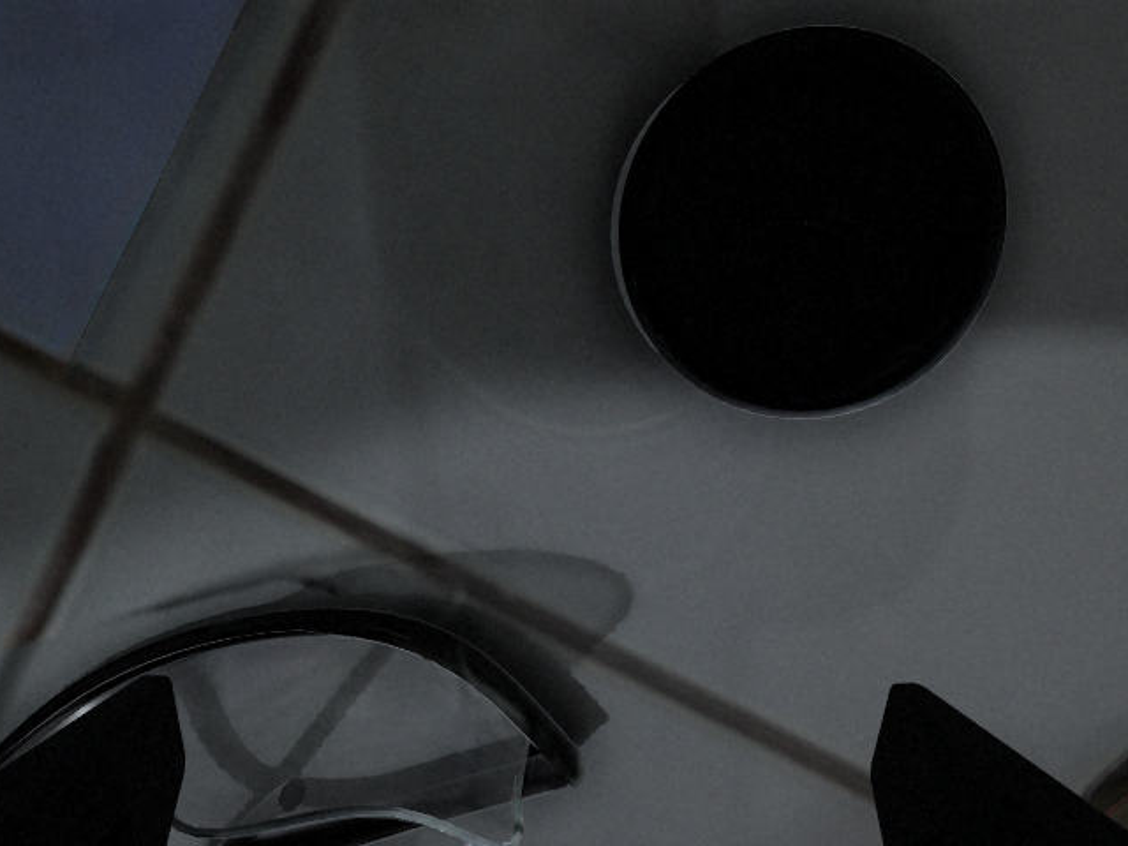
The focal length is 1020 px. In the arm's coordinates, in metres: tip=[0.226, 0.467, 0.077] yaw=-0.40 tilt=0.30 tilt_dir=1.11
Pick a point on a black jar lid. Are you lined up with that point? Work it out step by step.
Black jar lid: at (762, 214)
Going straight down, the gripper lands at: (523, 509)
Offset right in the picture ≈ 0.042 m
Offset up in the picture ≈ 0.057 m
Picture right, in the arm's axes = (cos(yaw), sin(yaw)) = (cos(-0.40), sin(-0.40)) = (0.921, -0.389)
Picture up, in the arm's axes = (-sin(yaw), cos(yaw)) = (0.389, 0.921)
Move = offset right × picture right + offset up × picture up = 0.042 × (0.921, -0.389) + 0.057 × (0.389, 0.921) = (0.061, 0.036) m
Goal = tip + move = (0.226, 0.467) + (0.061, 0.036) = (0.287, 0.503) m
Distance to move = √(0.061² + 0.036²) = 0.071 m
Lined up (within 0.02 m)? 0.071 ≥ 0.02, so no
